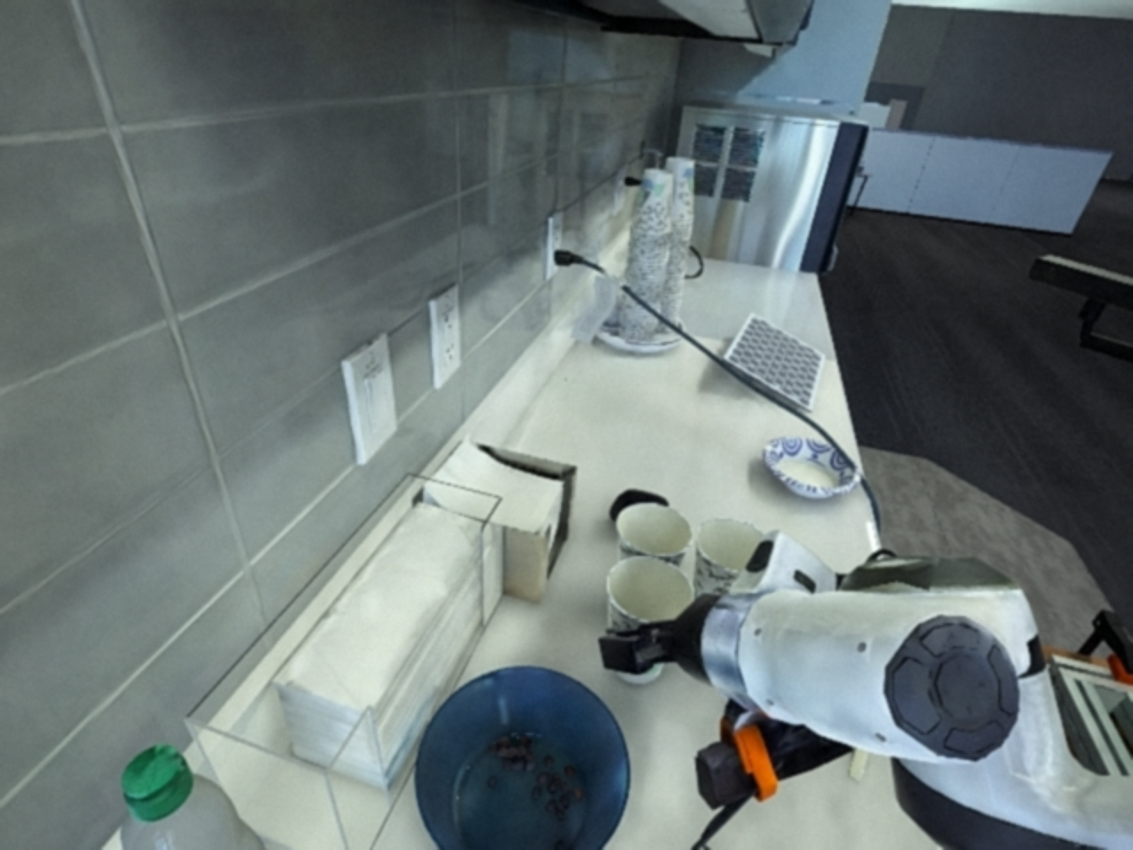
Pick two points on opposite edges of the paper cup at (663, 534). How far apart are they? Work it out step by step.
Real size ≈ 8.9 cm
Edge pixels: (616, 531), (693, 537)
Size in the image = √((693 − 616)² + (537 − 531)²) = 77 px
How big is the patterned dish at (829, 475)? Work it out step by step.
Real size ≈ 14.9 cm
Edge pixels: (768, 467), (858, 467)
Size in the image = 858 − 768 = 90 px
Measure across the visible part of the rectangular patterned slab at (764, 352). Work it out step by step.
Real size ≈ 19.9 cm
Edge pixels: (736, 335), (817, 384)
Size in the image = √((817 − 736)² + (384 − 335)²) = 95 px
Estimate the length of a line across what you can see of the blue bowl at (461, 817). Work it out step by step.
Real size ≈ 17.6 cm
Edge pixels: (416, 757), (628, 757)
Size in the image = 628 − 416 = 212 px
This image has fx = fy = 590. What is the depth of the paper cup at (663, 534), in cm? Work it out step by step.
Depth = focal length × real size / size in the image = 590 × 8.9 / 77 = 68.2 cm
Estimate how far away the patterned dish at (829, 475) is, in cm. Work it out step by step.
Depth = focal length × real size / size in the image = 590 × 14.9 / 90 = 97.7 cm
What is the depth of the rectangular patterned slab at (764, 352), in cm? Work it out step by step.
Depth = focal length × real size / size in the image = 590 × 19.9 / 95 = 123.6 cm
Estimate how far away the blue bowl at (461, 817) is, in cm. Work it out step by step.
Depth = focal length × real size / size in the image = 590 × 17.6 / 212 = 49.0 cm
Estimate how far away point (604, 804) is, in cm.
49.5
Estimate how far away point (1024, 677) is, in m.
0.35
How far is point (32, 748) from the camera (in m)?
0.33
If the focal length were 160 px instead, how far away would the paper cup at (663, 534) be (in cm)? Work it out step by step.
Depth = focal length × real size / size in the image = 160 × 8.9 / 77 = 18.5 cm
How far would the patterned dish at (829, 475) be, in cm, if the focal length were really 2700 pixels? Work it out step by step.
Depth = focal length × real size / size in the image = 2700 × 14.9 / 90 = 447.0 cm
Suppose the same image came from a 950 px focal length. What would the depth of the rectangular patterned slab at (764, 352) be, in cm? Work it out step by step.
Depth = focal length × real size / size in the image = 950 × 19.9 / 95 = 199.0 cm
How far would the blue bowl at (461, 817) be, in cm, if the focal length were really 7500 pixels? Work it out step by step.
Depth = focal length × real size / size in the image = 7500 × 17.6 / 212 = 622.6 cm
